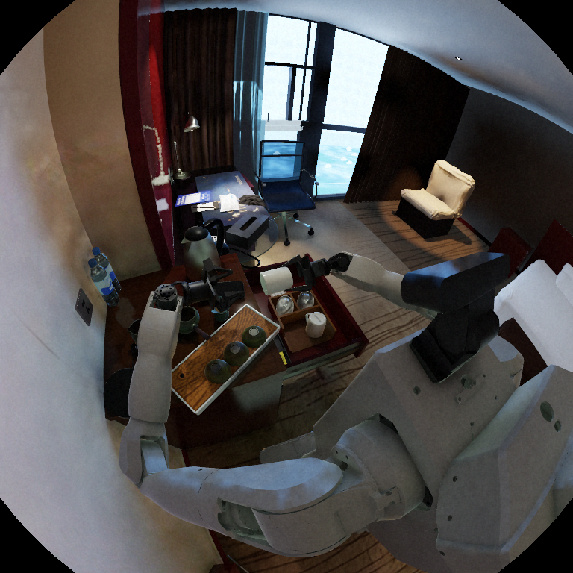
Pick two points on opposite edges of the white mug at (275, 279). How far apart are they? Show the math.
Real span ≈ 7.3 cm
Edges: (273, 269), (279, 291)
Apparent span = √((279 - 273)² + (291 - 269)²) = 23 px
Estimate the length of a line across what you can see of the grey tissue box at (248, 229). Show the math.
Real span ≈ 15.2 cm
Edges: (238, 220), (258, 239)
Apparent span = √((258 - 238)² + (239 - 220)²) = 28 px
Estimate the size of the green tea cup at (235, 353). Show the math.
Real span ≈ 7.7 cm
Edges: (227, 362), (245, 344)
Apparent span = √((245 - 227)² + (362 - 344)²) = 25 px
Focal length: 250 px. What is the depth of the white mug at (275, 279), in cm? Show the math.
Depth = focal length · real span / apparent span = 250 · 7.3 / 23 = 79.3 cm
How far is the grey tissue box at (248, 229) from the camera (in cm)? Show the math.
Depth = focal length · real span / apparent span = 250 · 15.2 / 28 = 135.7 cm
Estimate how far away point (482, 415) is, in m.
0.189
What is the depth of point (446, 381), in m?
0.222
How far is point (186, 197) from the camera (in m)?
1.604
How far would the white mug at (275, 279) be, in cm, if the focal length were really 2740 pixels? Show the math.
Depth = focal length · real span / apparent span = 2740 · 7.3 / 23 = 869.7 cm
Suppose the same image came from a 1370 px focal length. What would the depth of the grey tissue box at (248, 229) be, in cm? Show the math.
Depth = focal length · real span / apparent span = 1370 · 15.2 / 28 = 743.7 cm
